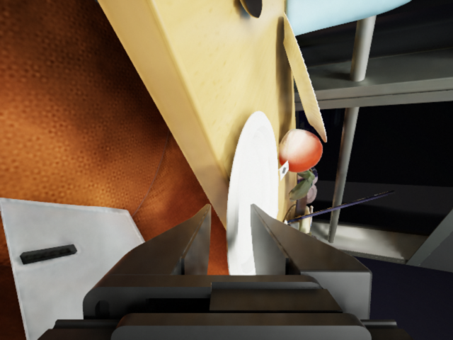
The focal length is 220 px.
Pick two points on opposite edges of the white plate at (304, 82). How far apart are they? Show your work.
Real size ~ 19.7 cm
Edge pixels: (283, 20), (320, 135)
Size in pixels = sqrt((320 - 283)**2 + (135 - 20)**2) = 121 px
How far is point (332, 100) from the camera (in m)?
0.614
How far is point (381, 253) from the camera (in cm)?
117.9
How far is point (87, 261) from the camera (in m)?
0.278
